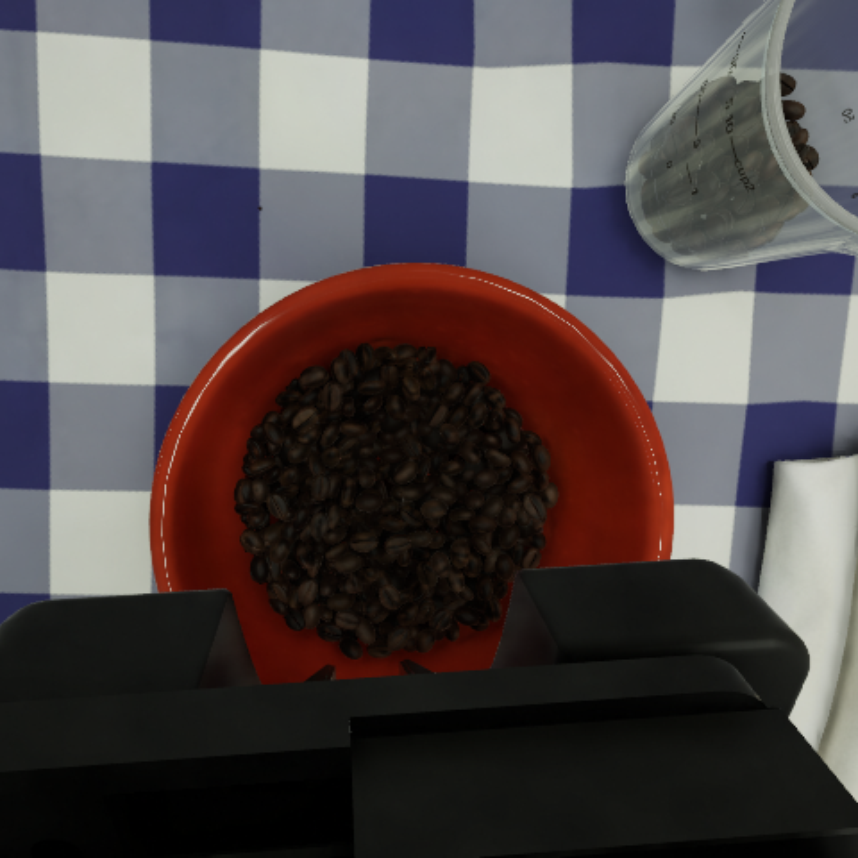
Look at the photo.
How far into the scene is point (365, 338), counting from the camera? Tell me briefly. Answer: Approximately 7.8 inches.
How much higher or lower than the tool line is point (365, 338), as seen by the wrist camera? Answer in a sentence. Answer: It's 2.8 inches up.
How far should the fingers shift up or down, in the wrist frame, to be in line with point (45, 317)? Tell me briefly. Answer: Just 2.8 inches up.
Operator question: is point (45, 317) to the gripper's left in this view? (Y/N) Answer: Y.
